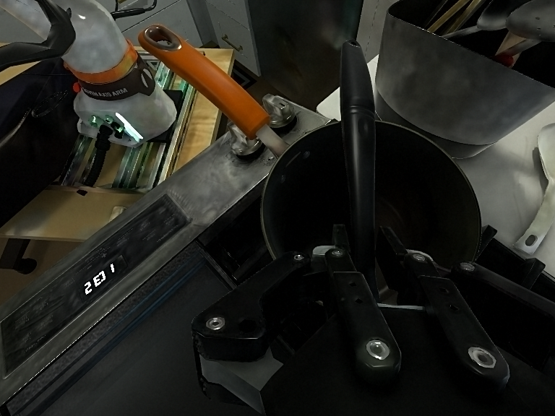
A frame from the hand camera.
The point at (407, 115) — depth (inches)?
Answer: approx. 13.4 inches
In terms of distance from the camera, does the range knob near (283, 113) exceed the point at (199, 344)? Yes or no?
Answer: yes
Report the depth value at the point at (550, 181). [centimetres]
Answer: approx. 31.4 centimetres
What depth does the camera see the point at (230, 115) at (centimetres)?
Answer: approx. 22.6 centimetres
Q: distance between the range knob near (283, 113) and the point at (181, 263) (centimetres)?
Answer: approx. 24.8 centimetres
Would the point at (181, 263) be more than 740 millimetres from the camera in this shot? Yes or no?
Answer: no
